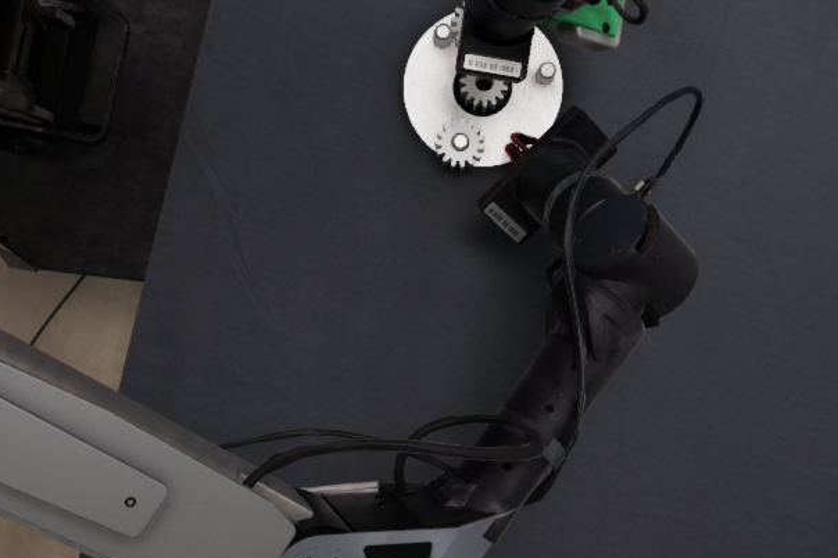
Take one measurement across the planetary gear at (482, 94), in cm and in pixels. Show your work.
Physical size ≈ 3.7 cm
Endpoints: (460, 91), (503, 98)
Size in the image = √((503 - 460)² + (98 - 91)²) = 44 px
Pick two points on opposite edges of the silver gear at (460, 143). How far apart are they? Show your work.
Physical size ≈ 4.2 cm
Endpoints: (437, 137), (484, 150)
Size in the image = √((484 - 437)² + (150 - 137)²) = 49 px
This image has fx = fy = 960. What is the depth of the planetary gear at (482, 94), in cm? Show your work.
Depth = focal length × physical size / size in the image = 960 × 3.7 / 44 = 80.7 cm
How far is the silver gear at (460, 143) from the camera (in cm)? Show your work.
Depth = focal length × physical size / size in the image = 960 × 4.2 / 49 = 82.3 cm
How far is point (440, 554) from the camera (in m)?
0.549
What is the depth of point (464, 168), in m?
0.828
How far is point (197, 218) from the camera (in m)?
0.856
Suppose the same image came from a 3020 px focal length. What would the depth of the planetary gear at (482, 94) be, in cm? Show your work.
Depth = focal length × physical size / size in the image = 3020 × 3.7 / 44 = 254.0 cm
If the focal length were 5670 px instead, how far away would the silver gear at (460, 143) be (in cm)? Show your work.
Depth = focal length × physical size / size in the image = 5670 × 4.2 / 49 = 486.0 cm
